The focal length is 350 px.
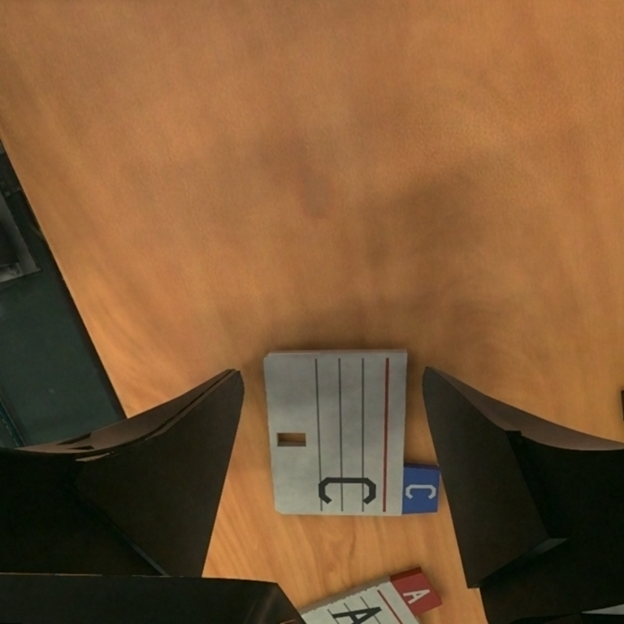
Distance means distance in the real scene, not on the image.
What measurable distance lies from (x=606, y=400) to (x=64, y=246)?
0.242 meters

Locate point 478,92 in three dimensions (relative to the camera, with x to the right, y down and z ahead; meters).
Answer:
(0.059, -0.078, 0.126)

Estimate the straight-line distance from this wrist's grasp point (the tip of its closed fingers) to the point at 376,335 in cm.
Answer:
2.6

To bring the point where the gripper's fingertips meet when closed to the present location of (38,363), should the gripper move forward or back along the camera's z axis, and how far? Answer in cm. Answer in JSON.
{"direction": "forward", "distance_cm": 2.7}

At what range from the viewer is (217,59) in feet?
0.419

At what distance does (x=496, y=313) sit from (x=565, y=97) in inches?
3.16

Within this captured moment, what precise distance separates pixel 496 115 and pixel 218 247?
0.115 metres

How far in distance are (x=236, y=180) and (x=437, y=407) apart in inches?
4.50

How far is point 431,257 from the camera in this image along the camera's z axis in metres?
0.142

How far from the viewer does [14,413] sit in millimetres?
178

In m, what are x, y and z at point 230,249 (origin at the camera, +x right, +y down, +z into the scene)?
(-0.034, -0.026, 0.146)

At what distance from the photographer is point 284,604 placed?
3.3 centimetres

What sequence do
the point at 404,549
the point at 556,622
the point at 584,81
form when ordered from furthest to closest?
the point at 404,549 → the point at 584,81 → the point at 556,622

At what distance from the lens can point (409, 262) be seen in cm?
14.3

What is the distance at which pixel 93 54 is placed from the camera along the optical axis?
13.0 centimetres

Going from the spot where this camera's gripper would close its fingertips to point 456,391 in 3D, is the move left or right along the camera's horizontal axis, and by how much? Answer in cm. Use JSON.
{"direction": "right", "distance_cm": 3.8}

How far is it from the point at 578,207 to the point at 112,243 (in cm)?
18.5

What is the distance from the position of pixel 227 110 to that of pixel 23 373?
0.509ft

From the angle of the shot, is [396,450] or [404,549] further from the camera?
[404,549]

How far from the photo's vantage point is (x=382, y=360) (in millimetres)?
150

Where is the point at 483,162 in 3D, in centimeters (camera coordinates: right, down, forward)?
(6.4, -5.6, 13.2)

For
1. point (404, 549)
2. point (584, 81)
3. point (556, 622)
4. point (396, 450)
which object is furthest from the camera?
point (404, 549)

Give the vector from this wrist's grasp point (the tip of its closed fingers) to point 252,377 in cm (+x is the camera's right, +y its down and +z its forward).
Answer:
(-3.4, 0.7, 1.8)

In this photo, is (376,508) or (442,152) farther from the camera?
(376,508)

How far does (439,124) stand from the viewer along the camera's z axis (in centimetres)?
12.9

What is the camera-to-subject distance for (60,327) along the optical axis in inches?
6.43

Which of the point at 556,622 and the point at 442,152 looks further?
the point at 442,152
